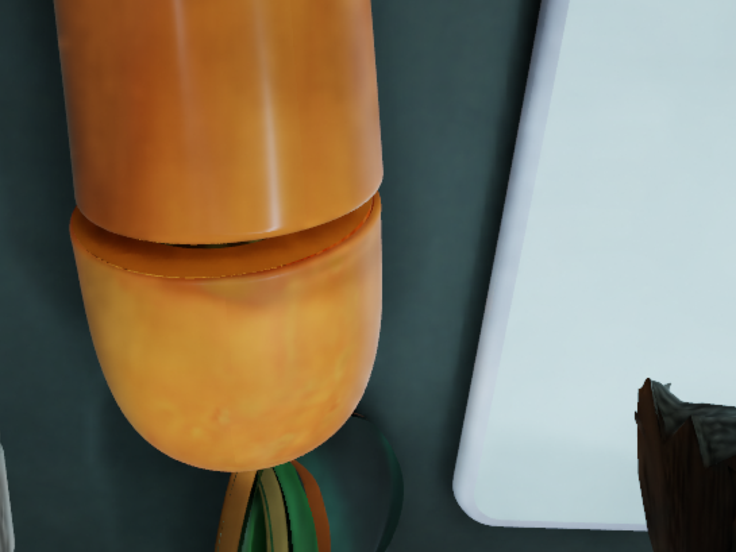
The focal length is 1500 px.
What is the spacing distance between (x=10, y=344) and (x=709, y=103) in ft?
0.34

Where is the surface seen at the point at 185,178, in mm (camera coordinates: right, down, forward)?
(-20, -11, 166)

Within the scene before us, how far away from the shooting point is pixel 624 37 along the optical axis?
199mm

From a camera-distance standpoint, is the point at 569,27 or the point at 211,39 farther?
the point at 569,27

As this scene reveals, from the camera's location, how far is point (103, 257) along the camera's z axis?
0.18 meters

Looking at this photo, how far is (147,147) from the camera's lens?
165 mm

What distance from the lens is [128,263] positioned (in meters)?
0.17

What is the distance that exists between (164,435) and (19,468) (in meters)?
0.05

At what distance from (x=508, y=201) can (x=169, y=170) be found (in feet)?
0.20

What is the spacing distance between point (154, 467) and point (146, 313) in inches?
2.37

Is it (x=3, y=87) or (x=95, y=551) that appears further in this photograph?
(x=95, y=551)

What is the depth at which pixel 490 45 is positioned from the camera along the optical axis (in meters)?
0.20

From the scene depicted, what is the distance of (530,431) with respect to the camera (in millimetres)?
227

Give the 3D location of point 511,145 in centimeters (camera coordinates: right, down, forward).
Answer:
(2.0, -1.8, 21.1)

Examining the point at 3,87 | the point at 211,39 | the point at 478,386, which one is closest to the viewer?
the point at 211,39

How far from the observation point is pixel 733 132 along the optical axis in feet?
0.68

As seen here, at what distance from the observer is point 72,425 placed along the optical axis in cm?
22.4

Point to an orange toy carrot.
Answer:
(241, 363)
